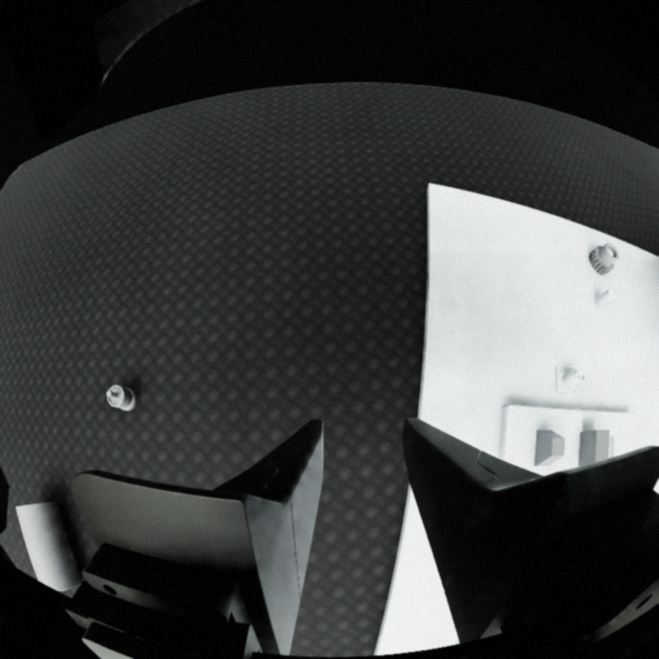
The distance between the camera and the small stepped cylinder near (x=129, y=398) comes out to 17.4 cm.
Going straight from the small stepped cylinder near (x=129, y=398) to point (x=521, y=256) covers 27.9 cm.
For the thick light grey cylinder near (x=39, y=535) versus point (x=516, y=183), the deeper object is point (x=516, y=183).
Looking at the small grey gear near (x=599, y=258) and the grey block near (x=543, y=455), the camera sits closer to the grey block.
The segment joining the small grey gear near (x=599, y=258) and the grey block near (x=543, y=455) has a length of 16.5 cm.
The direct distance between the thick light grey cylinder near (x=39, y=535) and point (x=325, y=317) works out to 23.7 cm.
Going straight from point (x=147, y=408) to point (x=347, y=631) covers 18.0 cm.
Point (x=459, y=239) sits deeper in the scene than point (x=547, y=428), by 5.1 cm.
